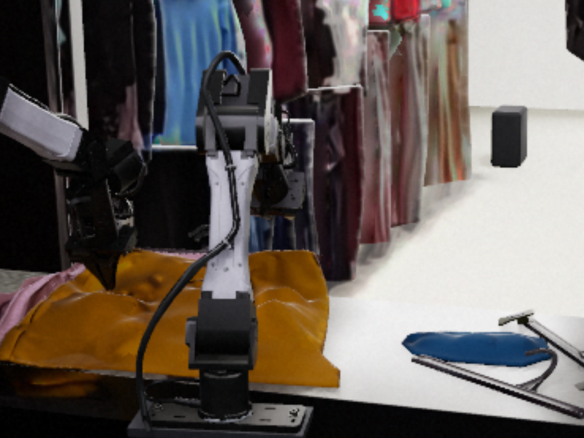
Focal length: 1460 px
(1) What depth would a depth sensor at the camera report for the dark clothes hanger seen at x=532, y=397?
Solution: 1.94 m.
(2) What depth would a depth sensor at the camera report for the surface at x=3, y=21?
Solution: 3.29 m.
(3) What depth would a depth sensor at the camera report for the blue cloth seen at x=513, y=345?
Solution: 2.11 m.
